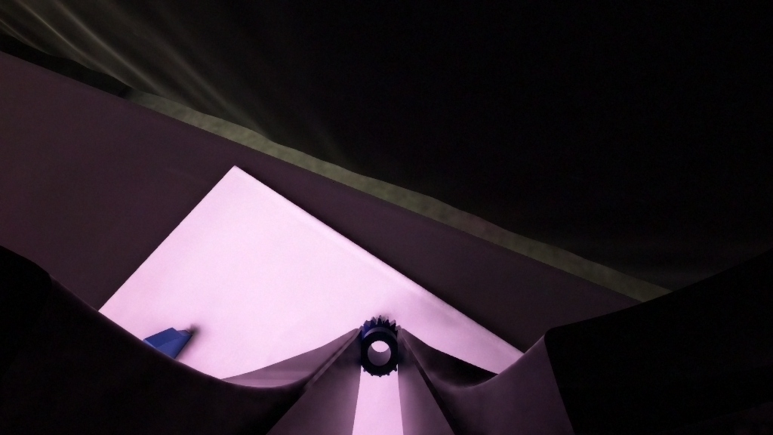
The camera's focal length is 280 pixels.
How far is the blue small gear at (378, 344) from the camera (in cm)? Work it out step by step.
Actual size ≈ 2.2 cm
Opposite edges: (375, 375), (381, 316)
Size in pixels = √((381 - 375)² + (375 - 316)²) = 59 px
Distance = focal length · actual size / size in pixels = 280 · 2.2 / 59 = 10.4 cm
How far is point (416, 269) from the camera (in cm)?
19.5
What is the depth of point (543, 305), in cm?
18.7
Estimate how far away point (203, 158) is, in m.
0.224
